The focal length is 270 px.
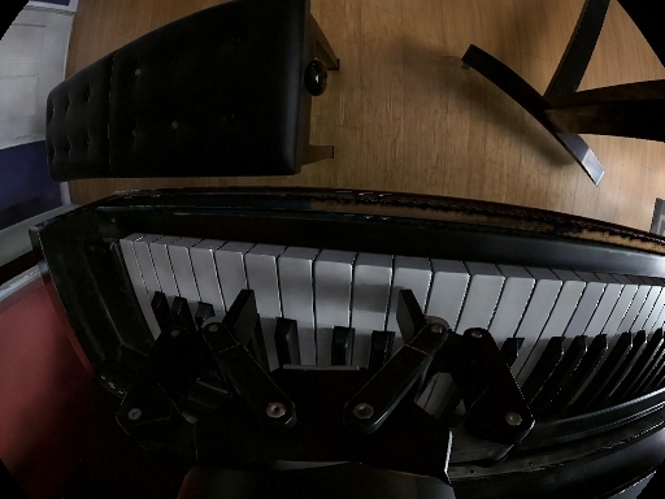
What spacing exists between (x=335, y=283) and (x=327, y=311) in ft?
0.073

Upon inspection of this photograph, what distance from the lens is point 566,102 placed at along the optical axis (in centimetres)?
40.9

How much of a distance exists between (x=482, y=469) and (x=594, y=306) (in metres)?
0.158

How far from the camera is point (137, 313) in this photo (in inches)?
8.76

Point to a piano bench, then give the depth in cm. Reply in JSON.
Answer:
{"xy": [256, 111], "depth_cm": 37.9}

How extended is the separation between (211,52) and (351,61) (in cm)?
53.5

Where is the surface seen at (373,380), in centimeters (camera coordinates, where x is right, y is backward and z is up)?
(1.3, -8.1, -4.3)

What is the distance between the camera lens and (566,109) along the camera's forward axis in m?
0.419

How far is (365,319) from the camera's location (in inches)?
6.68

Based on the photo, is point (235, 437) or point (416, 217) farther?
point (416, 217)

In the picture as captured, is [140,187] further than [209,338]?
Yes

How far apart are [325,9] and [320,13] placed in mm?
23

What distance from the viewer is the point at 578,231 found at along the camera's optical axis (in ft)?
0.493

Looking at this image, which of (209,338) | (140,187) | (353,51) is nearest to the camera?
(209,338)

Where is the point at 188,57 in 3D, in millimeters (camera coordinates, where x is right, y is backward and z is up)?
(-266, -363, 354)

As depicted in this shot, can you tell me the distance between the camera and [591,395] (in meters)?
0.150

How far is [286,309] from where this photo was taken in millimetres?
180

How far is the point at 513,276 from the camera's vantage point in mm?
142
